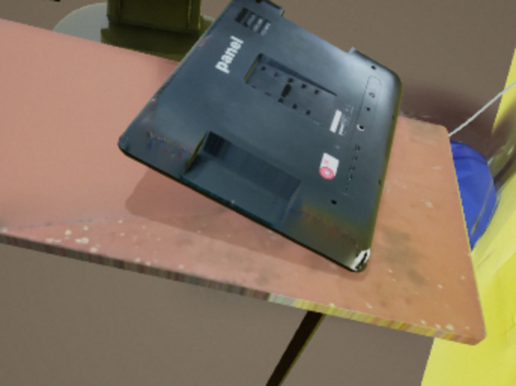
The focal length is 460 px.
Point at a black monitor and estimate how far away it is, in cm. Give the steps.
Position in the image: (233, 108)
Opposite edges: (176, 66), (386, 174)
Apparent span = √((386 − 176)² + (174 − 66)²) = 236 px
True span ≈ 33.0 cm
Distance from the camera = focal length × true span / apparent span = 460 × 33.0 / 236 = 64.3 cm
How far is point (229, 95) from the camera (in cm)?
62.0
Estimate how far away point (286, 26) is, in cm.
76.7
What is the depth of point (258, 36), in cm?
71.9
